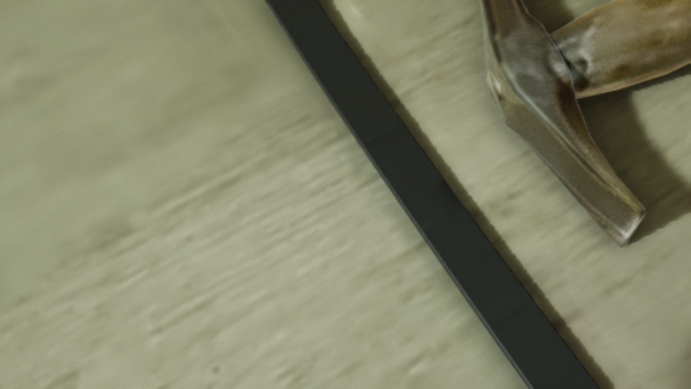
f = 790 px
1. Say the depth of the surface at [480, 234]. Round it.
Around 25cm.
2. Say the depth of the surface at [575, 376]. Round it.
Around 22cm.
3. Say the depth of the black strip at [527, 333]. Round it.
Around 23cm.
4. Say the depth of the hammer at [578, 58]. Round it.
Around 25cm.
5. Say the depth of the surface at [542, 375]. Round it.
Around 23cm.
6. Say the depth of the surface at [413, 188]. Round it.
Around 25cm.
